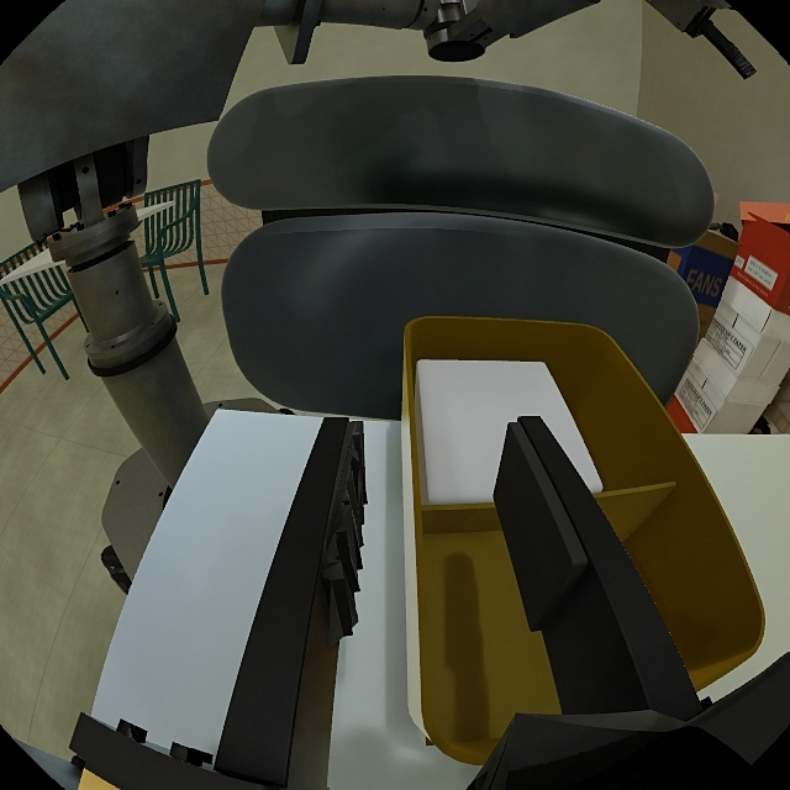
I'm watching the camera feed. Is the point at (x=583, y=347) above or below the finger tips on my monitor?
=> above
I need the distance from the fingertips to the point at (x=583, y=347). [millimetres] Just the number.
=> 179
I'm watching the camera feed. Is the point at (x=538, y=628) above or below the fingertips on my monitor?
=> below
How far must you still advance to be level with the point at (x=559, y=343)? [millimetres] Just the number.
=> 134
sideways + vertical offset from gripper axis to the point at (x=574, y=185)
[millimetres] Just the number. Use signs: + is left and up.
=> [-217, 130]
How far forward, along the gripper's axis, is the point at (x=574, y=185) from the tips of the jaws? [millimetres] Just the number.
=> 362
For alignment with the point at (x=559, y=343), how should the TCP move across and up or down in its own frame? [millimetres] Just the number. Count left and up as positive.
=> [-100, -11]
